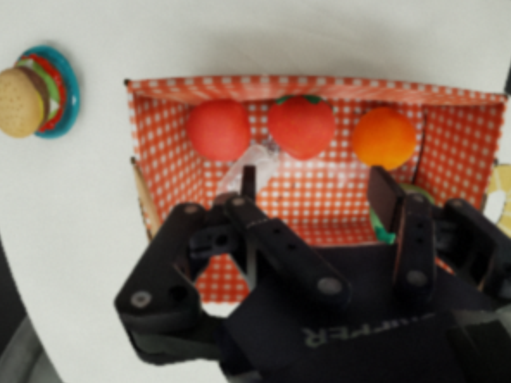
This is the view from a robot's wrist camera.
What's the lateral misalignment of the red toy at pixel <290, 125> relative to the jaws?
0.7 cm left.
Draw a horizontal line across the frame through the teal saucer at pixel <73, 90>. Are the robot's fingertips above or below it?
Below.
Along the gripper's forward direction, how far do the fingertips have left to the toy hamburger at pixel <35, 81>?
Approx. 7.5 cm.
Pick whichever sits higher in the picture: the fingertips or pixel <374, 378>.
The fingertips.
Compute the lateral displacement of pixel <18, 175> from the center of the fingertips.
32.9 cm left.
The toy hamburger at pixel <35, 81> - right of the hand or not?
No.
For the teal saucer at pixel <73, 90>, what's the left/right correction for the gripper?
20.7 cm left.
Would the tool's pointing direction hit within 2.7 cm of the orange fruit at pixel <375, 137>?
No.
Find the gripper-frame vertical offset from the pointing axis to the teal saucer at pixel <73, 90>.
3.7 cm up.
